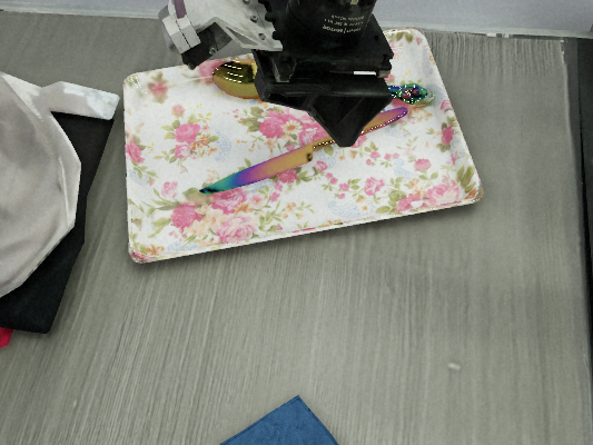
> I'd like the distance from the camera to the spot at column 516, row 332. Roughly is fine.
52 centimetres
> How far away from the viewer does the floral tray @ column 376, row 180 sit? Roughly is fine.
60 centimetres
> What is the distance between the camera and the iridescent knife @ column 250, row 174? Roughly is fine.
61 centimetres
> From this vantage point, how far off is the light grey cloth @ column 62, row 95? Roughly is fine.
66 centimetres
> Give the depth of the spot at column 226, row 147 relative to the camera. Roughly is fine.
63 centimetres
